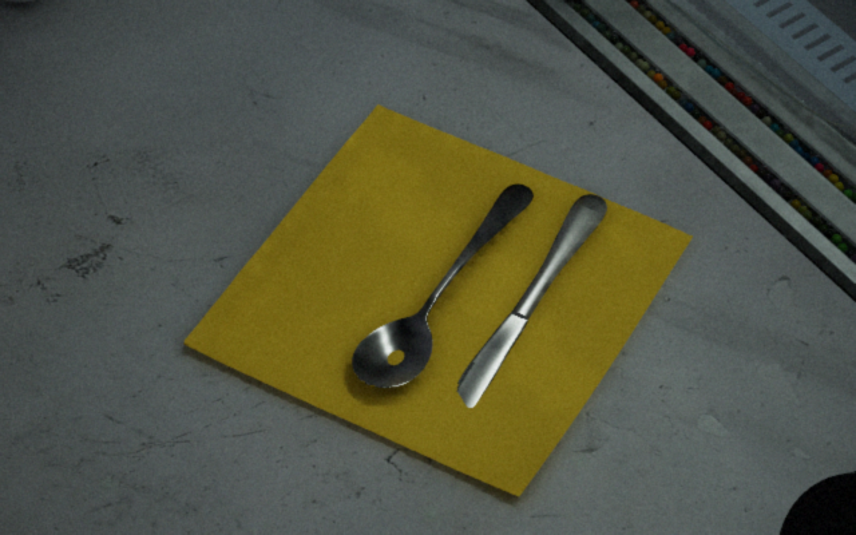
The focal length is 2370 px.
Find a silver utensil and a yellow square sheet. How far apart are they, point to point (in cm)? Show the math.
Silver utensil: at (388, 340), depth ≈ 123.2 cm
Yellow square sheet: at (369, 241), depth ≈ 127.8 cm
Difference across the image ≈ 5.3 cm
Depth difference = 127.8 - 123.2 = 4.6 cm
Total distance = √(difference across the image² + depth difference²) = √(5.3² + 4.6²) = 7.0 cm
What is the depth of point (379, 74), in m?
1.363
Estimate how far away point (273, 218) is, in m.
1.290
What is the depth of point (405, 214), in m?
1.291
